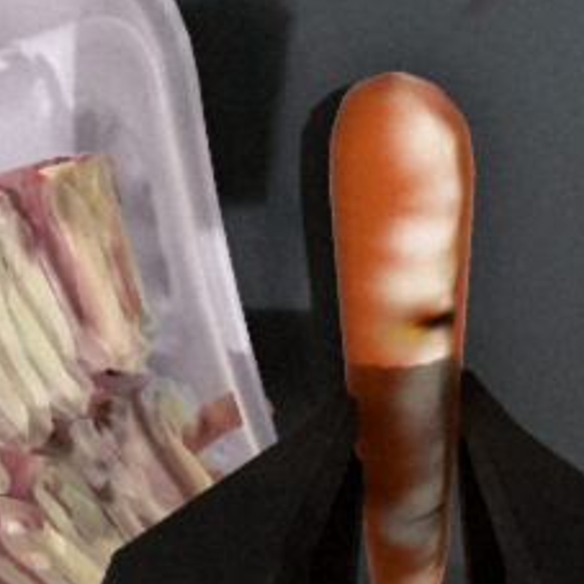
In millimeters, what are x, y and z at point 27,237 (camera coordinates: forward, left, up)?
(92, 53, 11)

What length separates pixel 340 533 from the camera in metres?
0.093

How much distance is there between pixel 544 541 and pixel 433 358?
0.045m

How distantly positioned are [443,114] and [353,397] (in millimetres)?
54

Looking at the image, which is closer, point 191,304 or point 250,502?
point 250,502

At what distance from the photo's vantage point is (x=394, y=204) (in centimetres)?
7.1

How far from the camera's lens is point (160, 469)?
14.7 cm

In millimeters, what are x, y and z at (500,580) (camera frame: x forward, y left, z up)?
(79, -37, -56)

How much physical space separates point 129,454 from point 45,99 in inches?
3.64

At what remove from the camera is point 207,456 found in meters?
0.159

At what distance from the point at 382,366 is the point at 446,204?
0.100ft

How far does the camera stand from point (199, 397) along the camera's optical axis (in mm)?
144

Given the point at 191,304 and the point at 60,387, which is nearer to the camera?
the point at 60,387

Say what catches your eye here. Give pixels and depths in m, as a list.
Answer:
- white tray [86,52]: 0.101 m
- orange sausage [397,366]: 0.085 m

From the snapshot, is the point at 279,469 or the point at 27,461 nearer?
the point at 279,469

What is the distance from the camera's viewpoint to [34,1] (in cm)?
8.6

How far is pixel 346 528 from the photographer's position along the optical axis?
9.3cm

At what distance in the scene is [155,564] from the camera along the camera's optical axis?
47mm
